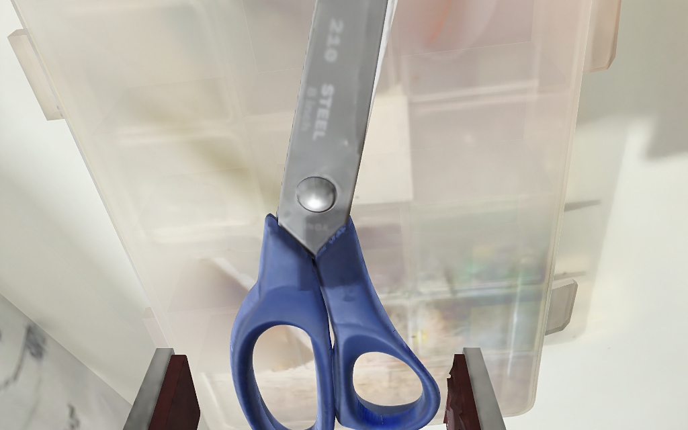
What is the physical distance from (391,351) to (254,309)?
1.65 inches

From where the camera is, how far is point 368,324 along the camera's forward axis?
16.0 cm

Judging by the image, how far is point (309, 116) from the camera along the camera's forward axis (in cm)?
12.6

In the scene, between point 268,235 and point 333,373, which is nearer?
point 268,235

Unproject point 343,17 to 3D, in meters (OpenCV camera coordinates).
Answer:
(0.000, -0.040, 0.114)

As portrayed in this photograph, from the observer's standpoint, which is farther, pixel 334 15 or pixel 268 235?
pixel 268 235

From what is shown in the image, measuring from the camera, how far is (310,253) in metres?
0.149

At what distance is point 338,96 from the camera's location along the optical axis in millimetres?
124

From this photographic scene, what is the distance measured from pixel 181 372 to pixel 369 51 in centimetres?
7.7

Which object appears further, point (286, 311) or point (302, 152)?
point (286, 311)

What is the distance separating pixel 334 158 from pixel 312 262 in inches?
1.28

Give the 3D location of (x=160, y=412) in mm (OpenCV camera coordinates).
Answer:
(-35, 38, 108)

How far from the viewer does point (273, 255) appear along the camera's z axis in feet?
0.483

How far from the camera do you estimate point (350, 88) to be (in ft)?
0.402

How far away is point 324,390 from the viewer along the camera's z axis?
17.9 centimetres

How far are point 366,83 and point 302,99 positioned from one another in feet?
0.048

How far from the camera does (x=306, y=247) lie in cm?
14.8
